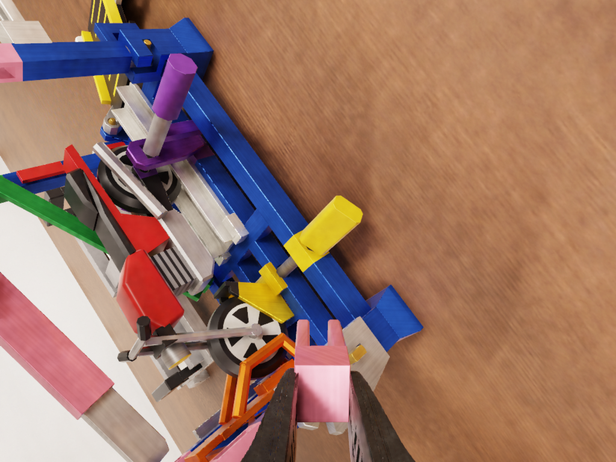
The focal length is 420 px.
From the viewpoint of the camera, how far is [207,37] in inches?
9.92

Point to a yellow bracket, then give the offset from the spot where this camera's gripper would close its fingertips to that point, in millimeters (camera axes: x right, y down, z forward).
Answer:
(260, 293), offset (-32, -6, 124)

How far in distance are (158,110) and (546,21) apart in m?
0.17

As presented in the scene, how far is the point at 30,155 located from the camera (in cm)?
55.0

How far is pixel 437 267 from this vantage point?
20.4 centimetres

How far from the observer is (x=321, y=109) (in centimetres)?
21.6

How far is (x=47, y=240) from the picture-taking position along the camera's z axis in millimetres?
624

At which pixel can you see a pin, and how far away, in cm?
(347, 218), 19.5 cm

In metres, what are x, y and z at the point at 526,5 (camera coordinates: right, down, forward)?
(0.075, -0.077, 0.143)

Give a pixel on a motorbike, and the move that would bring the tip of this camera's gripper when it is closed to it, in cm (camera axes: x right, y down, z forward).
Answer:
[178,266], offset (-7.5, -2.3, 10.9)

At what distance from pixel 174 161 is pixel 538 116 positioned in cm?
18.7

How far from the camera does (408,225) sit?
0.21m

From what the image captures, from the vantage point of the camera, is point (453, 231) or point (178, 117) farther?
point (178, 117)

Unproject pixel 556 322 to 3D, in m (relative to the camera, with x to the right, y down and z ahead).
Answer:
(0.104, 0.038, 0.175)

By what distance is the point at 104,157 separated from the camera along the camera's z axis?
0.767 ft

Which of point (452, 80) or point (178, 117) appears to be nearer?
point (452, 80)

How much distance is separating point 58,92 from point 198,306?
0.26 meters

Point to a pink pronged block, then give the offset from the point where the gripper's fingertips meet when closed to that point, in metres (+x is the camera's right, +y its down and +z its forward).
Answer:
(333,379), offset (0.003, -0.003, -0.009)

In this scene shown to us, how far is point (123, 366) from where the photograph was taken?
59.6 centimetres

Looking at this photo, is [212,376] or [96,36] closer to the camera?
[96,36]

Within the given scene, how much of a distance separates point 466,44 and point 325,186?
3.94 inches
